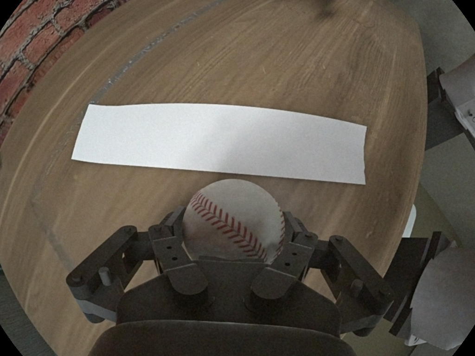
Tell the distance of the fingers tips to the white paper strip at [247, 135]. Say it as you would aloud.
Ninety-four millimetres.
